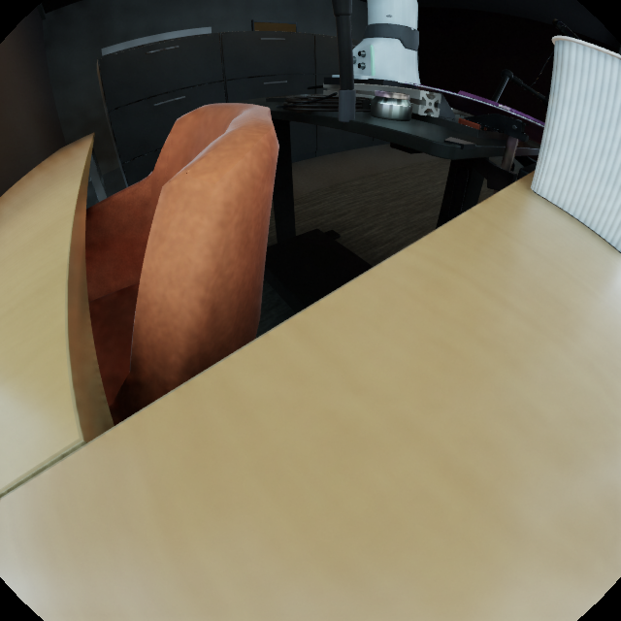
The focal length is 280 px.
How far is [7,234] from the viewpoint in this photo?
0.642ft

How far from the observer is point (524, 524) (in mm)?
41

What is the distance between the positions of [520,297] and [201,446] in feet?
0.417

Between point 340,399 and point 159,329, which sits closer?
point 340,399

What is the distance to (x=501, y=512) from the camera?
0.045 m

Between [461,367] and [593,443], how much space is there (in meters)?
0.058

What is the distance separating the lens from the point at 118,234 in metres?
0.518

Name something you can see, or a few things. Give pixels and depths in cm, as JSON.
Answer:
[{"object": "small jar", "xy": [380, 103], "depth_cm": 30.4}]

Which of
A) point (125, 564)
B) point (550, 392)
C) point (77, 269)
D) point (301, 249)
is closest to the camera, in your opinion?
point (125, 564)

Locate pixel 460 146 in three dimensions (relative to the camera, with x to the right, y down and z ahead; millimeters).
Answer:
(154, -169, 227)

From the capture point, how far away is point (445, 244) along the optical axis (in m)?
0.121

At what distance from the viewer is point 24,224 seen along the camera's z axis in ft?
0.660

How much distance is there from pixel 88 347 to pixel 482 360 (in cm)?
16.5

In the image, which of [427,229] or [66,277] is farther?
[427,229]

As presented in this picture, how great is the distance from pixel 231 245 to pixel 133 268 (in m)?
0.592

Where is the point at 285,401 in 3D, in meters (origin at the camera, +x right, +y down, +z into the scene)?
(-0.006, 0.024, 0.071)

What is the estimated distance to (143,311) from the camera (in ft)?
0.454

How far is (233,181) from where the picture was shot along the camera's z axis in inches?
4.74
